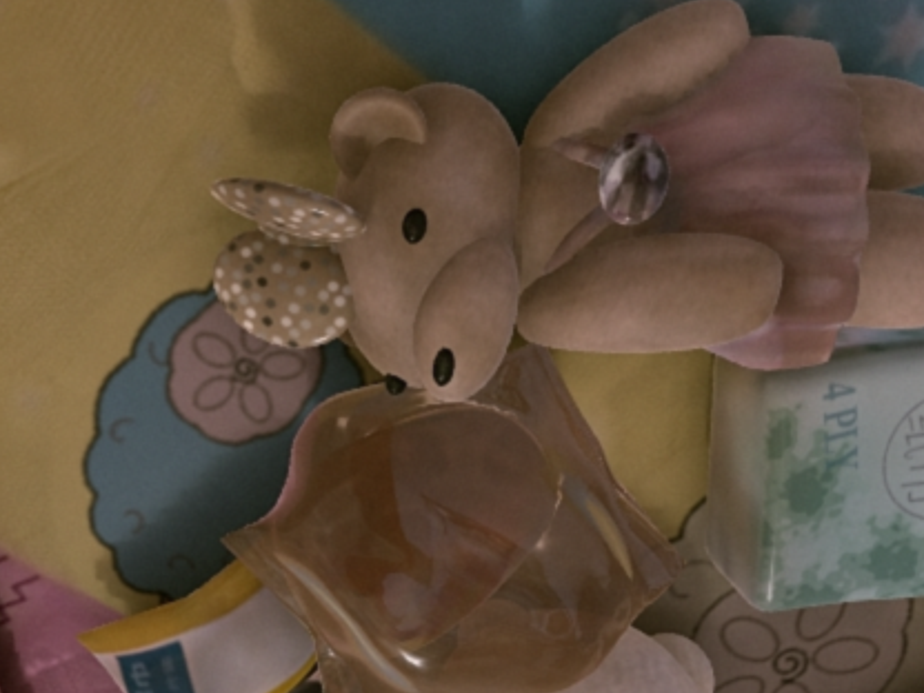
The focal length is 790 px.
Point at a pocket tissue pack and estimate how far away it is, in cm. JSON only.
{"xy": [838, 445], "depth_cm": 14.4}
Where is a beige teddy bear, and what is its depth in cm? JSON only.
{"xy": [654, 221], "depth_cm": 12.8}
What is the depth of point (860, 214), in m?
0.119
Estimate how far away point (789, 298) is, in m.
0.122
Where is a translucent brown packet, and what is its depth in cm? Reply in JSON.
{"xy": [425, 580], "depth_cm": 11.5}
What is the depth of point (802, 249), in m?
0.120
